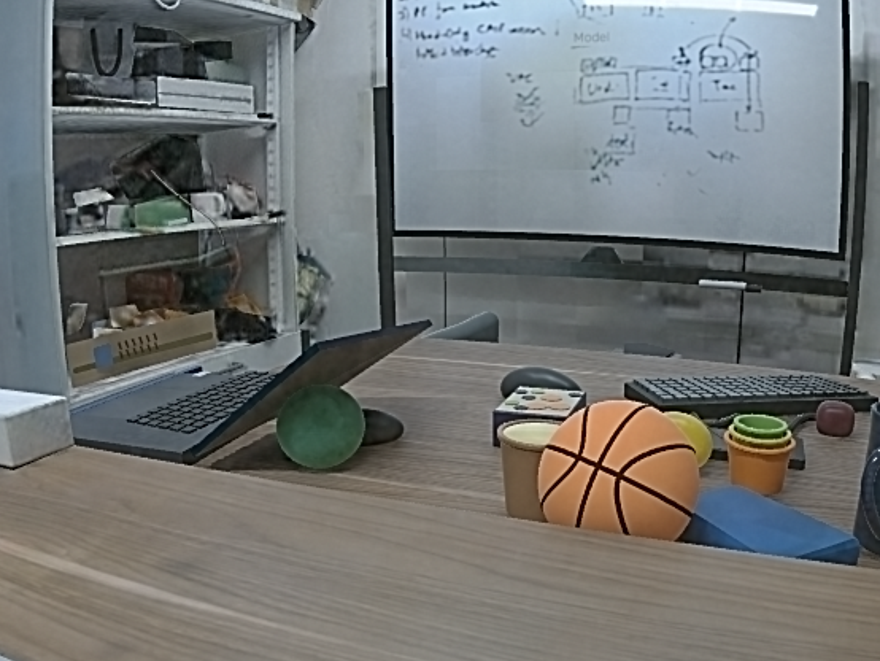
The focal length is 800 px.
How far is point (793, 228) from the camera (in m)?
1.763
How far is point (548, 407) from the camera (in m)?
0.778
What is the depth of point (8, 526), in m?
0.485
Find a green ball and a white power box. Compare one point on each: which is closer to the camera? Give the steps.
Green ball: at (304, 425), depth ≈ 69.3 cm
White power box: at (29, 415), depth ≈ 60.0 cm
Depths: 60.0 < 69.3
Closer to the camera: white power box
